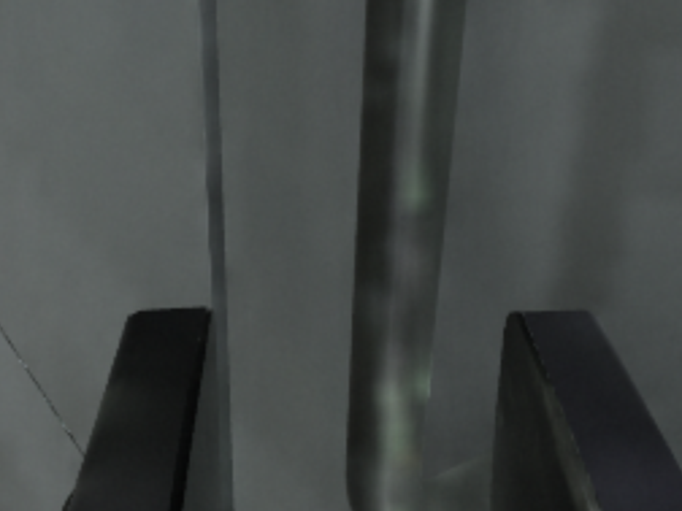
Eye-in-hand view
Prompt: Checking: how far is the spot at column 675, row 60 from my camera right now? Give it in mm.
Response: 92 millimeters.

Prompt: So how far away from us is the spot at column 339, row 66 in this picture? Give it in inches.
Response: 5.4 inches.

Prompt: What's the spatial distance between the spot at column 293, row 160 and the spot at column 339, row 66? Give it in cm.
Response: 2.3 centimeters.

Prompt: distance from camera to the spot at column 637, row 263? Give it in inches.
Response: 4.1 inches.

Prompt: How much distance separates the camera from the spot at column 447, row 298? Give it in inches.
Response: 5.2 inches.

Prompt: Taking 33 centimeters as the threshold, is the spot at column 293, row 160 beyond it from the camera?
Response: No.

